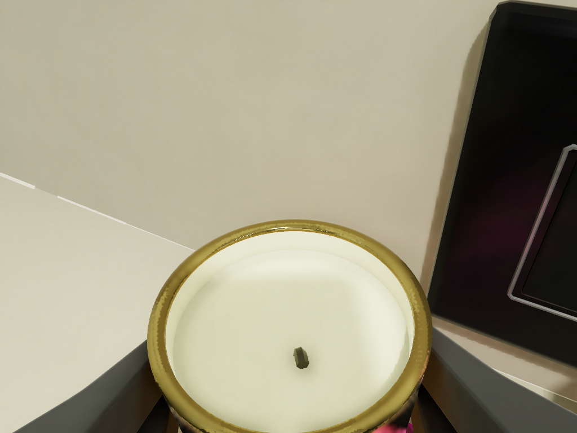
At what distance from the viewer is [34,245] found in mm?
220

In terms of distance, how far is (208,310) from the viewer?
0.344 feet

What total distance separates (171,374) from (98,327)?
11.4 cm

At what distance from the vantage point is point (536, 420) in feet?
0.213

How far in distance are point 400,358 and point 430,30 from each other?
70 millimetres

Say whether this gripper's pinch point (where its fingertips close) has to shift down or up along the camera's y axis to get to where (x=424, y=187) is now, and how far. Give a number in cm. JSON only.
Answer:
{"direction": "up", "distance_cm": 3.7}

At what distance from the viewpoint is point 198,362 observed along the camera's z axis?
0.096 m

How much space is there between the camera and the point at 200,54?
0.480ft

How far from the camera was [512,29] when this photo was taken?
0.095m

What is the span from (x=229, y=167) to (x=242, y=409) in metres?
0.097

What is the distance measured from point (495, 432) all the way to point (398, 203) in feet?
0.279

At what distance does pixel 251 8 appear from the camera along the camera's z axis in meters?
0.129

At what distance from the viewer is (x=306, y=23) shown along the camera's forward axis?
0.124 metres

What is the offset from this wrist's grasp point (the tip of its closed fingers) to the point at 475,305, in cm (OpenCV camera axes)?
(5.2, -0.4, 2.7)

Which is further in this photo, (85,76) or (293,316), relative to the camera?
(85,76)

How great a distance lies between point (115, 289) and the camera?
0.200m

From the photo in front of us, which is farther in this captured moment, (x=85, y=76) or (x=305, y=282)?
(x=85, y=76)

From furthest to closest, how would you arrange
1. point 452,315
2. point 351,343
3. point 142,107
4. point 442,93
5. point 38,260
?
point 38,260 → point 142,107 → point 452,315 → point 442,93 → point 351,343

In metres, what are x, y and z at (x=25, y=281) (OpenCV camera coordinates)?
(-0.107, 0.026, 0.205)

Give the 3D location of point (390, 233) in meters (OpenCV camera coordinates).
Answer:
(0.031, 0.005, 0.153)

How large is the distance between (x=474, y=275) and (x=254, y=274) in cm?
6.3

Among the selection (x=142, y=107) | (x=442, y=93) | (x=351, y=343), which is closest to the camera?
(x=351, y=343)

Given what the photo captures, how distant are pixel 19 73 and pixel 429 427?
0.628ft

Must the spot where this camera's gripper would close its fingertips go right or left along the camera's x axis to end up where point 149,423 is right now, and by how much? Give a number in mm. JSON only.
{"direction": "left", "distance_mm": 29}

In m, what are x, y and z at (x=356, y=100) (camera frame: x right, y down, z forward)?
(0.018, -0.030, 0.130)

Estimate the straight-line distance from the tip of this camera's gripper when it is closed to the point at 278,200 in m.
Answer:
0.063

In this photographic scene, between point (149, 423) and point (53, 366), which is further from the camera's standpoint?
point (53, 366)
